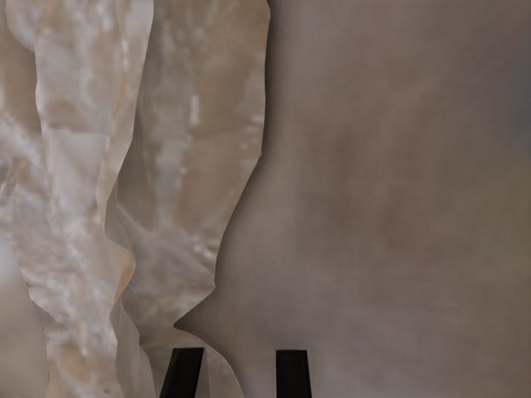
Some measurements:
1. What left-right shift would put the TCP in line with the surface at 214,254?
Left: 0.7 cm
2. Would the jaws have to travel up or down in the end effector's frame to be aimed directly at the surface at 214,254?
Up
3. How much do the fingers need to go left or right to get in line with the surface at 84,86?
Left: 3.5 cm
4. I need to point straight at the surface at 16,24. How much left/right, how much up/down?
Left: 5.5 cm, up: 7.8 cm
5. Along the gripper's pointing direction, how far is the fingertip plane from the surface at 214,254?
~1.6 cm
